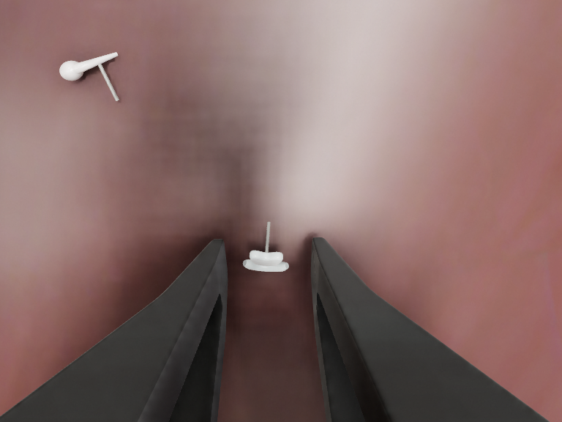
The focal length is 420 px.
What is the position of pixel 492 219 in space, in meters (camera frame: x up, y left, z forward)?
(-0.002, -0.060, 0.118)

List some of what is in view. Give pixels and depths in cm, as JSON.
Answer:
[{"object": "white earring", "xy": [256, 259], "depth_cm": 10.9}]

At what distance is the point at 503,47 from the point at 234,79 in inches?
2.74

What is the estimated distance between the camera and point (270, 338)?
4.94 inches

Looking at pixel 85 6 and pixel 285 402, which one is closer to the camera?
pixel 85 6

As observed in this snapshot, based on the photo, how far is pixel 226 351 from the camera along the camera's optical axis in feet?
0.414

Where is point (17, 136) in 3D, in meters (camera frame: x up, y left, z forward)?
(0.020, 0.069, 0.110)

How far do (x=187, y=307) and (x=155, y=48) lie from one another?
0.068 m

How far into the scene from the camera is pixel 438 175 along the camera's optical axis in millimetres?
115

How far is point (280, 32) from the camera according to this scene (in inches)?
4.13

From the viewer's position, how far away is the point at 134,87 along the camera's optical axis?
0.107 m

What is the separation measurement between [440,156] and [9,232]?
121mm

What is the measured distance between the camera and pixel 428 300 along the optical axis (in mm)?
124

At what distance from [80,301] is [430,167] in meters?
0.107

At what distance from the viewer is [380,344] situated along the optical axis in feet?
0.201

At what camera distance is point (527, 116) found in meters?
0.112

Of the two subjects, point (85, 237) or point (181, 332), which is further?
point (85, 237)
